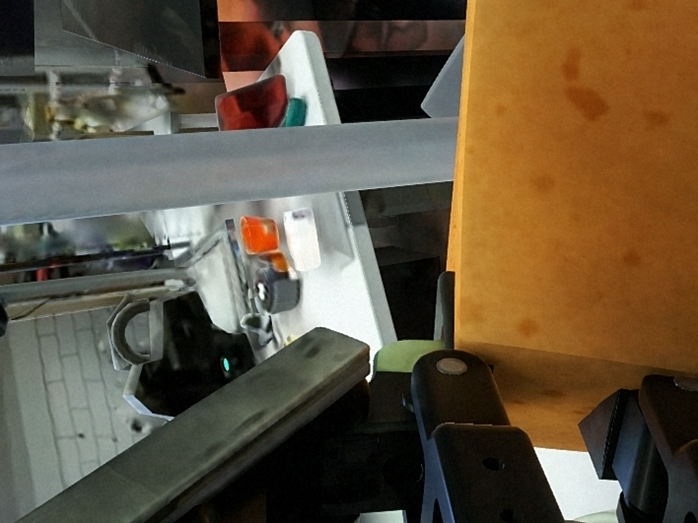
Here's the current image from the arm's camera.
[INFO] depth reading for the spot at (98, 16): 148.4 cm
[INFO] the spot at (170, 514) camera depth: 8.9 cm
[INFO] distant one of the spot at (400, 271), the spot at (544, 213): the spot at (400, 271)
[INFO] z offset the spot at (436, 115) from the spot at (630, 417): 45.7 cm
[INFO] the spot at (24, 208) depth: 25.9 cm
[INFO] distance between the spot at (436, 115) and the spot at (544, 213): 47.3 cm
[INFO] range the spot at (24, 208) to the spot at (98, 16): 133.5 cm
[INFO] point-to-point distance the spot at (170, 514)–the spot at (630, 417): 7.6 cm
